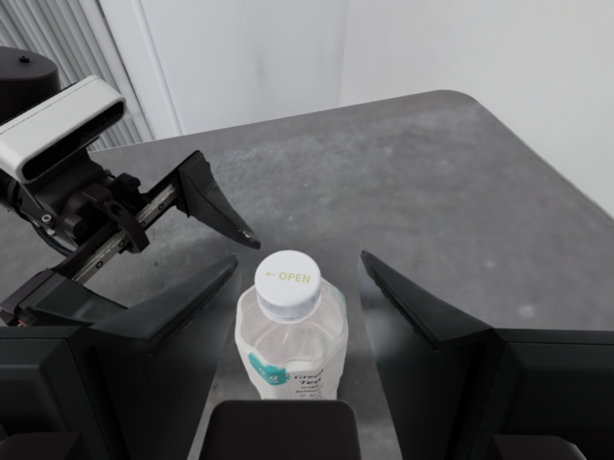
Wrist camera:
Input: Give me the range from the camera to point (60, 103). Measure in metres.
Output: Roughly 0.201 metres
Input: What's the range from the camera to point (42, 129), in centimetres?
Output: Roughly 19.2 centimetres
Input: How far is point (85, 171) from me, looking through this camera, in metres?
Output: Roughly 0.242 metres
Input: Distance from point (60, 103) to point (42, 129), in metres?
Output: Roughly 0.020 metres
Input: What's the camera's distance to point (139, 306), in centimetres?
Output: Roughly 8.0 centimetres
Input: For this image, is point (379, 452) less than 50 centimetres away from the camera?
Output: Yes
